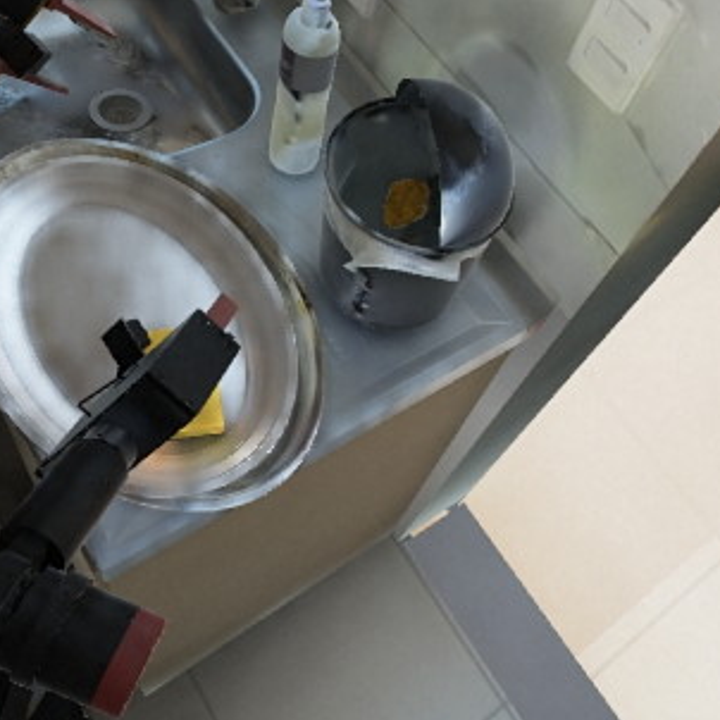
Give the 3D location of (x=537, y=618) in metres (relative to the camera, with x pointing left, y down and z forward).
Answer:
(-0.358, 0.514, 1.670)

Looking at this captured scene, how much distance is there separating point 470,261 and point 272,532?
46.0 cm

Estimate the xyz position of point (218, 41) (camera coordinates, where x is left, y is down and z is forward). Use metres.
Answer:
(0.194, -0.436, 1.091)

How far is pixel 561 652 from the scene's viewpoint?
1.647 meters

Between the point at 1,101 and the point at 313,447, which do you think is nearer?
the point at 313,447

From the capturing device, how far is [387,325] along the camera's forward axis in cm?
89.5

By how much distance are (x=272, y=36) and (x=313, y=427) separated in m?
0.591

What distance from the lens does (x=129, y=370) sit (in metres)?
0.616

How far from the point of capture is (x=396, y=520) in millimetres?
1613

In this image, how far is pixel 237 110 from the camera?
44.09 inches

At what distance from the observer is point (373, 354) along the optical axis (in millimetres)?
892

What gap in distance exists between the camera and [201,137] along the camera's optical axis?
3.760 feet

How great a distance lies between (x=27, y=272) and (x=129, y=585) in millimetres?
337

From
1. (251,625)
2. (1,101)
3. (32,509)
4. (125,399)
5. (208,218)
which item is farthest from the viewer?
(251,625)

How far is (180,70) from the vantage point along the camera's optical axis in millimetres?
1187

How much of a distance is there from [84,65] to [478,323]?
70.3 centimetres

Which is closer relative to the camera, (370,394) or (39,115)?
(370,394)
